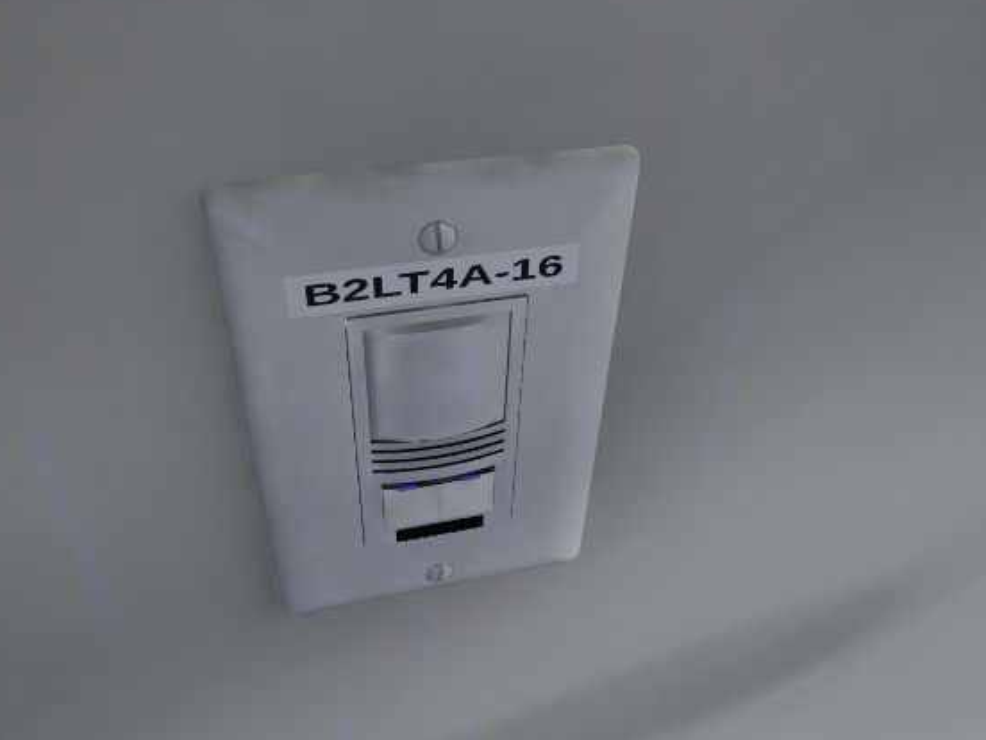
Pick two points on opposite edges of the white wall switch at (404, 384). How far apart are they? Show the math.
Physical span: about 7.4 cm
Edge pixels: (237, 400), (608, 365)
Span in pixels = sqrt((608 - 237)^2 + (400 - 365)^2) = 373 px
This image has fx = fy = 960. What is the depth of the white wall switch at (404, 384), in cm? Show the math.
Depth = focal length * physical span / span in pixels = 960 * 7.4 / 373 = 19.0 cm
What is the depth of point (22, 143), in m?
0.140
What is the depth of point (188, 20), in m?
0.135
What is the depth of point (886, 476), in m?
0.268
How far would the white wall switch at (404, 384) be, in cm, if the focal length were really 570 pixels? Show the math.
Depth = focal length * physical span / span in pixels = 570 * 7.4 / 373 = 11.3 cm
